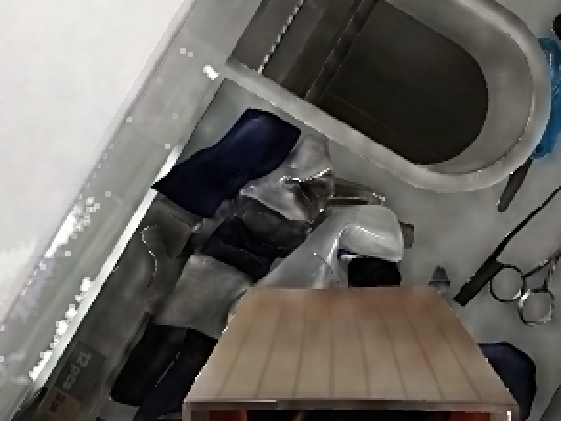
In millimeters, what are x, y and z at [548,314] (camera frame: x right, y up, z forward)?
(194, -74, 399)

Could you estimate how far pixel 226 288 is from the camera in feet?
1.118

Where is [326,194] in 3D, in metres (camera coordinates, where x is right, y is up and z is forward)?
(0.028, 0.012, 0.341)

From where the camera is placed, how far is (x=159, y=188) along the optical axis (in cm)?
37.1

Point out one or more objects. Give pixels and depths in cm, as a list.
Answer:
- dark cloth [269, 140]: 34.1 cm

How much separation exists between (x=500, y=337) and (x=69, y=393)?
0.960 ft

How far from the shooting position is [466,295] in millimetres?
398

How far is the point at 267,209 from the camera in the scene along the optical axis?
1.185 feet

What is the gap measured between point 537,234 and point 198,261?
0.242 meters

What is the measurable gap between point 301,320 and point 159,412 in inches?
10.10

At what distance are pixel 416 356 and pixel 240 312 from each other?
52 mm

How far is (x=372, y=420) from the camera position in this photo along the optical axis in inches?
6.11

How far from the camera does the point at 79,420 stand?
388 millimetres

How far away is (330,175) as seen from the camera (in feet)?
1.096

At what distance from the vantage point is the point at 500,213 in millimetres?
395
